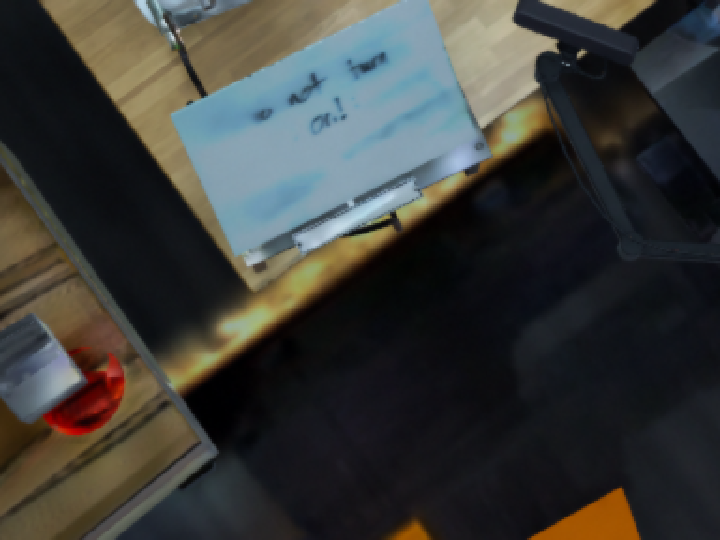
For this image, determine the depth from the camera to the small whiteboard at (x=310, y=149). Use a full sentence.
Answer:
The small whiteboard at (x=310, y=149) lies at roughly 4.38 m from the camera.
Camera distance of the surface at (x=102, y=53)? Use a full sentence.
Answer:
From where the picture was taken, the surface at (x=102, y=53) is about 4.71 m away.
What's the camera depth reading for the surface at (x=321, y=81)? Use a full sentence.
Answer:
From the lens, the surface at (x=321, y=81) is about 4.31 m away.
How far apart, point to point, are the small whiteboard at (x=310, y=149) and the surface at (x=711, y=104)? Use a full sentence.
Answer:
As the crow flies, the small whiteboard at (x=310, y=149) to the surface at (x=711, y=104) is 0.69 m.
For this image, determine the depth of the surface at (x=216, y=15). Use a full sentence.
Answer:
Relative to the camera, the surface at (x=216, y=15) sits at a depth of 4.72 m.
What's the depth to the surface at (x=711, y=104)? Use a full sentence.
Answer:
The estimated depth of the surface at (x=711, y=104) from the camera is 4.69 m.
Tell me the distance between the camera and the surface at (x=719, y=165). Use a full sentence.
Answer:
Measured from the camera, the surface at (x=719, y=165) is 4.68 m away.
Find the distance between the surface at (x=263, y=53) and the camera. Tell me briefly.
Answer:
The surface at (x=263, y=53) sits 4.71 m from the camera.
